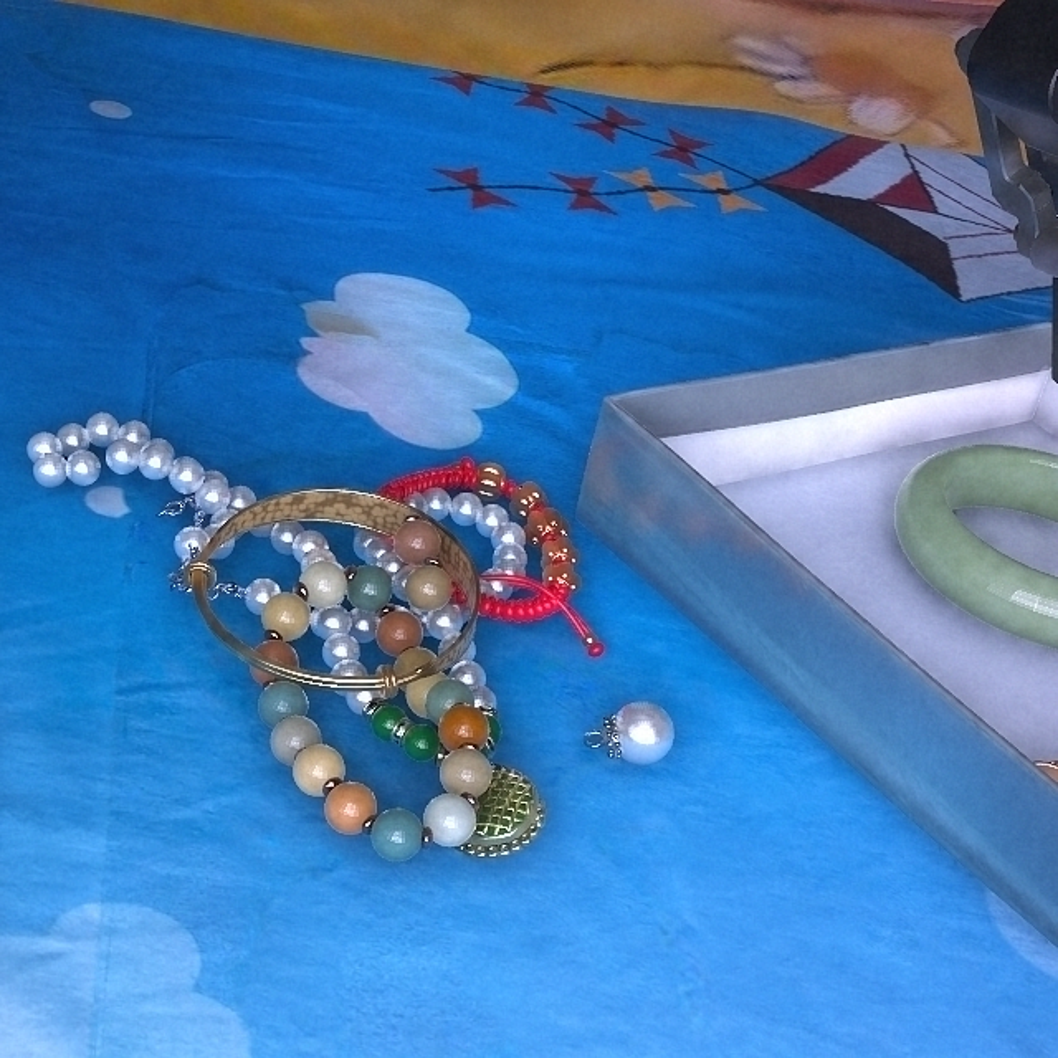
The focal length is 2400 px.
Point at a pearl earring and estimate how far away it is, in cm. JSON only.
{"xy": [652, 738], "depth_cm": 51.1}
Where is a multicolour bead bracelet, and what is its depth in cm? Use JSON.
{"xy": [404, 843], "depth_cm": 46.6}
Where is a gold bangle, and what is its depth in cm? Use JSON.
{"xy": [290, 508], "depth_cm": 54.0}
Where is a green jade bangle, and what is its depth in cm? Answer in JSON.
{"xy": [1027, 590], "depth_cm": 58.4}
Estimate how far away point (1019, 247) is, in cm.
52.1
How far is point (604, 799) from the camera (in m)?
0.507
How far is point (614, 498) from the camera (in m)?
0.585
